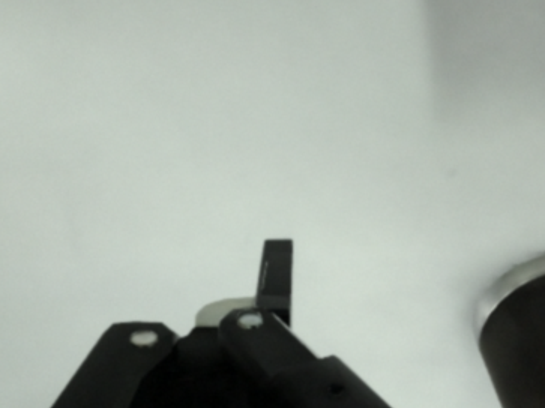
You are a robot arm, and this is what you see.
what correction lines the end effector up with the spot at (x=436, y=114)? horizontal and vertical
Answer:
You'd go 21 mm to the right and 17 mm up.
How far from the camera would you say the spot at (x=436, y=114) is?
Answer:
Estimated at 257 mm.
